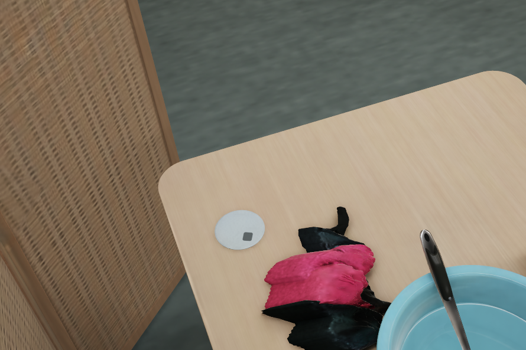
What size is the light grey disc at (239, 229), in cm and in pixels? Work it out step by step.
Real size ≈ 7.8 cm
Endpoints: (214, 229), (264, 229)
Apparent size = 264 − 214 = 50 px
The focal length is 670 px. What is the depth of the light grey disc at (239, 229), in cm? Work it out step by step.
Depth = focal length × real size / apparent size = 670 × 7.8 / 50 = 104.5 cm
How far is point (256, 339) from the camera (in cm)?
92.8
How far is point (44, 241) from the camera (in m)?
1.30
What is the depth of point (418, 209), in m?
1.07
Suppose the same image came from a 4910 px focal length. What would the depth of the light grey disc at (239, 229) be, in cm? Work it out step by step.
Depth = focal length × real size / apparent size = 4910 × 7.8 / 50 = 766.0 cm
